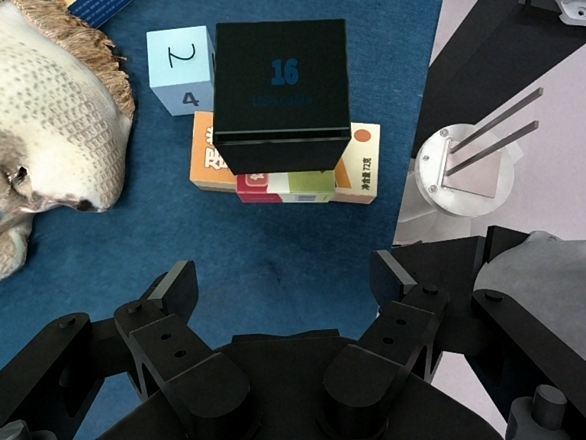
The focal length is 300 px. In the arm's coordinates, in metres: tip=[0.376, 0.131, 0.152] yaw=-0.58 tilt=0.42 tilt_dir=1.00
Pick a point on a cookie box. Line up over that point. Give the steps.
Cookie box: pixel (288, 185)
Where the gripper would land: (285, 265)
Offset right in the image ≈ 0.007 m
Offset up in the image ≈ 0.080 m
Image right, in the arm's axes = (cos(yaw), sin(yaw)) = (cos(-0.58), sin(-0.58)) = (0.836, -0.548)
Image up, in the arm's axes = (-sin(yaw), cos(yaw)) = (0.548, 0.836)
Move = offset right × image right + offset up × image up = 0.007 × (0.836, -0.548) + 0.080 × (0.548, 0.836) = (0.050, 0.063) m
Goal = tip + move = (0.376, 0.131) + (0.050, 0.063) = (0.426, 0.194) m
Distance to move = √(0.050² + 0.063²) = 0.080 m
Lined up to begin with (within 0.02 m)? 0.080 ≥ 0.02, so no
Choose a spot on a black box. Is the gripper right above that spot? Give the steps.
Black box: pixel (299, 121)
Where the gripper would land: (285, 265)
Offset right in the image ≈ 0.016 m
Offset up in the image ≈ 0.106 m
Image right, in the arm's axes = (cos(yaw), sin(yaw)) = (cos(-0.58), sin(-0.58)) = (0.836, -0.548)
Image up, in the arm's axes = (-sin(yaw), cos(yaw)) = (0.548, 0.836)
Move = offset right × image right + offset up × image up = 0.016 × (0.836, -0.548) + 0.106 × (0.548, 0.836) = (0.071, 0.080) m
Goal = tip + move = (0.376, 0.131) + (0.071, 0.080) = (0.447, 0.211) m
Distance to move = √(0.071² + 0.080²) = 0.107 m
Lined up (within 0.02 m)? 0.107 ≥ 0.02, so no
